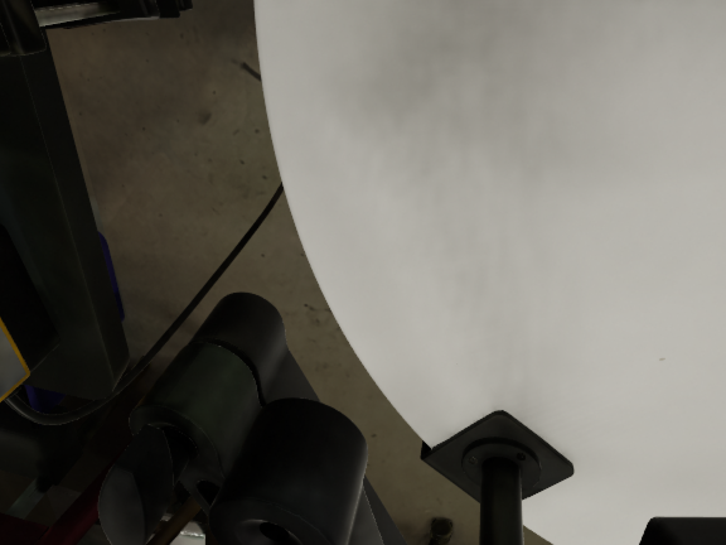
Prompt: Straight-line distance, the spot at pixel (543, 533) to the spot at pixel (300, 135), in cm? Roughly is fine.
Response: approx 37 cm

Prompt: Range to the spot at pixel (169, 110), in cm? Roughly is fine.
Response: About 108 cm.

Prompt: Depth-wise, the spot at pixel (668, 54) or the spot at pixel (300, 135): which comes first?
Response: It's the spot at pixel (668, 54).

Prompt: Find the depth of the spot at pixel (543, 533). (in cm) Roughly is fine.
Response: About 44 cm from the camera.

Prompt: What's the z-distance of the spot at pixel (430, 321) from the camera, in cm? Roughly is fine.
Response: 36 cm from the camera.

